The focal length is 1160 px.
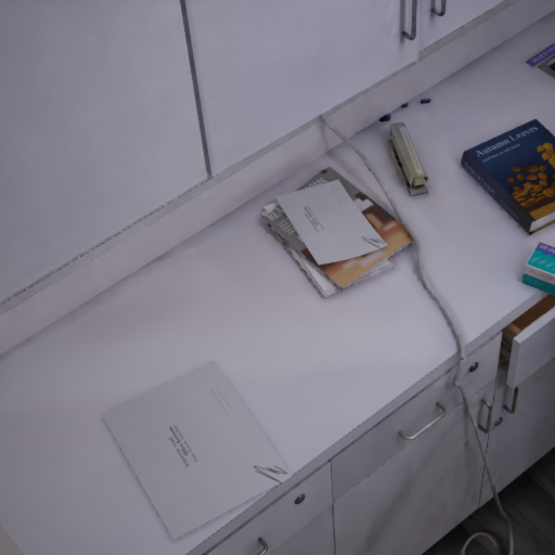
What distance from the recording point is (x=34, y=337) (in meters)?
2.302

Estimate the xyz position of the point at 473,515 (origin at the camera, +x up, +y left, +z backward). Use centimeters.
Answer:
(-60.3, -49.6, -295.0)

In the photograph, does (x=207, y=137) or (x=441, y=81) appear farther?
(x=441, y=81)

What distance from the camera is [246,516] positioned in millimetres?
2044

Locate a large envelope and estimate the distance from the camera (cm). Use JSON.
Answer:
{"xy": [201, 478], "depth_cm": 206.9}

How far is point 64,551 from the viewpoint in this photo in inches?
78.66

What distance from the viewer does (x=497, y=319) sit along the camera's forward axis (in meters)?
2.257

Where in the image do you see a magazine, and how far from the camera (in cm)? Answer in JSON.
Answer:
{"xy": [399, 239], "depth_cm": 238.1}

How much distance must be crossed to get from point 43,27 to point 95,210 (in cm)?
34.5

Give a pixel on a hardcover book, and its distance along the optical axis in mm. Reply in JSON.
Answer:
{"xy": [512, 157], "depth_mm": 2473}

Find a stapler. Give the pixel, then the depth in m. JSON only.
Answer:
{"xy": [399, 152], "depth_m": 2.500}

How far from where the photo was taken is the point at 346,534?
2.395 m

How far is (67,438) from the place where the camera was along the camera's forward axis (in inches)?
84.44

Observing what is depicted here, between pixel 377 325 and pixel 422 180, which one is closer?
pixel 377 325

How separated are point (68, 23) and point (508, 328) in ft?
3.909

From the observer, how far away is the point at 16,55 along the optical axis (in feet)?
4.877

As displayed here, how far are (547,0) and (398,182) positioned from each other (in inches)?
26.60

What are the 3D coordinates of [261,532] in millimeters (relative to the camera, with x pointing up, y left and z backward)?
(-465, 29, -2122)

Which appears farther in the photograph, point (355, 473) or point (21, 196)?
point (355, 473)

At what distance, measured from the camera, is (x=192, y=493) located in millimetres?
2050

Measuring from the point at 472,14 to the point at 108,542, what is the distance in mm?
1128
